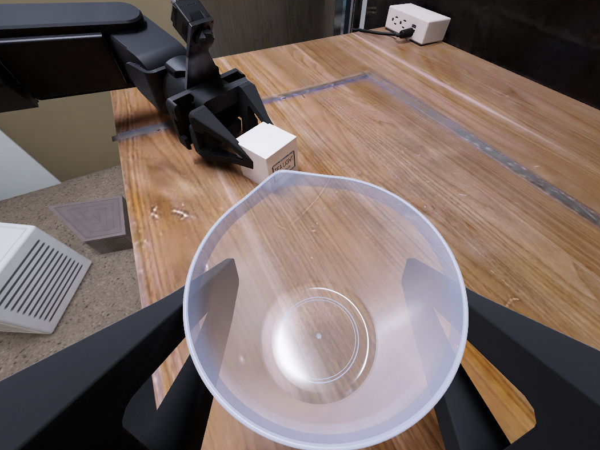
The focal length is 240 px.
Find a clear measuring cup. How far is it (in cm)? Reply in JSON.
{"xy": [316, 277], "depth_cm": 15.6}
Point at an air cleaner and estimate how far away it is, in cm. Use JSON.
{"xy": [4, 295], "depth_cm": 84.4}
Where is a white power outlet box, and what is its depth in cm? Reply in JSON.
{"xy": [416, 20], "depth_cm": 55.8}
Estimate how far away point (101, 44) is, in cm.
27.9
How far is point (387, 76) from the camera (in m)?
0.479
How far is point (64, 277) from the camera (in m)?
1.055
